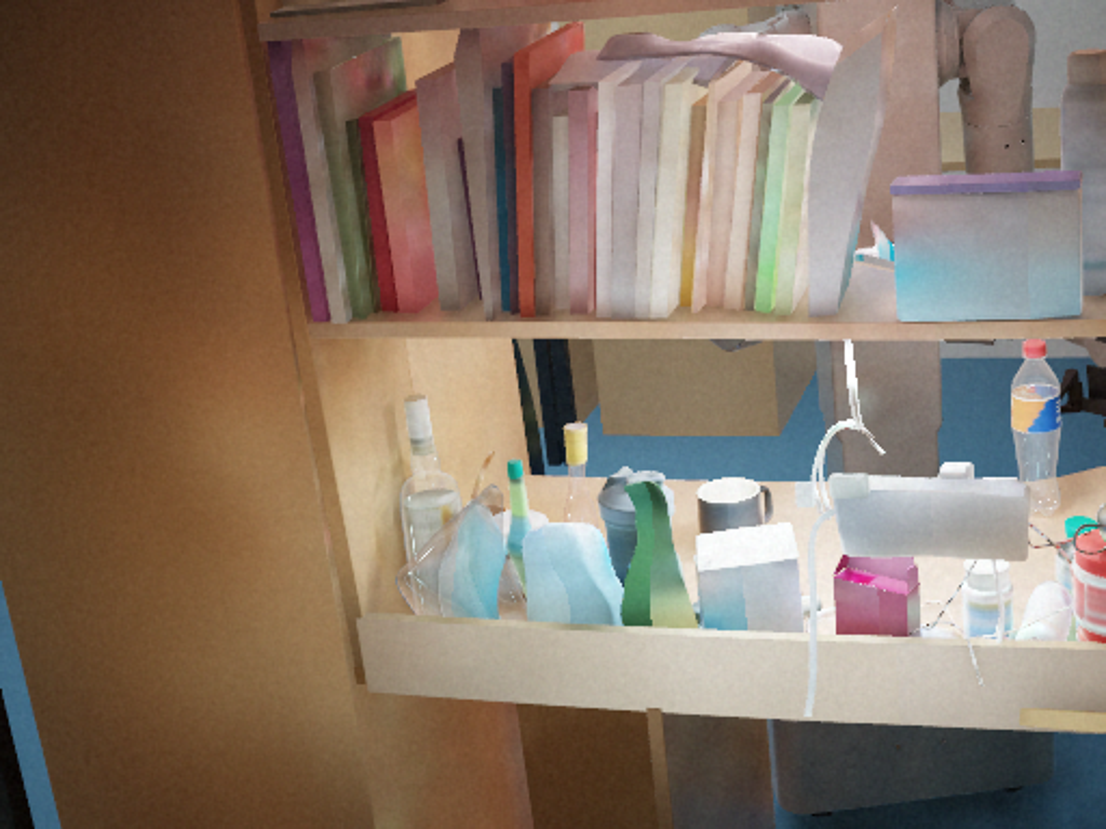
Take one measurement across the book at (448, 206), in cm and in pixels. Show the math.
True span ~ 28.6 cm
Opposite edges: (434, 71), (460, 308)
Span in the image = sqrt((460 - 434)**2 + (308 - 71)**2) = 238 px
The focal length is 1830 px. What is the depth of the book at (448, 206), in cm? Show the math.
Distance = focal length * true span / span in the image = 1830 * 28.6 / 238 = 219.9 cm
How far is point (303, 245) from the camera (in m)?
2.199
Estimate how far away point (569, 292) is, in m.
2.160
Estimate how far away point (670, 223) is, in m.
2.055
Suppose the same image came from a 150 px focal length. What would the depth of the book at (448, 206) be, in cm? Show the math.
Distance = focal length * true span / span in the image = 150 * 28.6 / 238 = 18.0 cm
